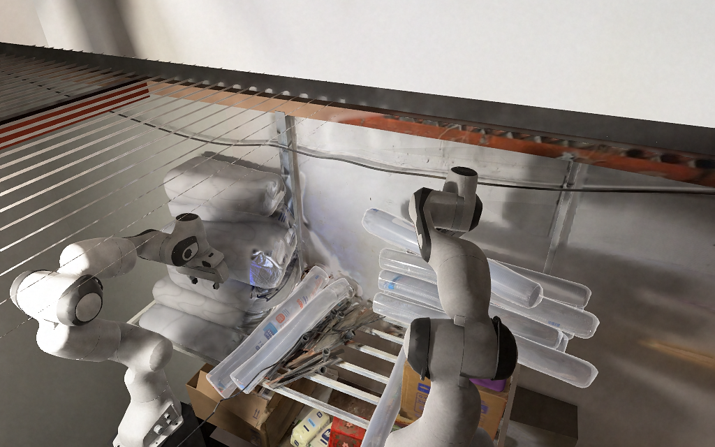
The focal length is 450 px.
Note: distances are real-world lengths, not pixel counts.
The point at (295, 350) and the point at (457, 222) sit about 2.8 feet from each other.
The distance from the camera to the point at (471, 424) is 2.8 feet.
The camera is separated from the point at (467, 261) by 3.0 feet.
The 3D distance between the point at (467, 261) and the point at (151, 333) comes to 3.1 feet.
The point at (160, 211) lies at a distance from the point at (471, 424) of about 6.3 feet.
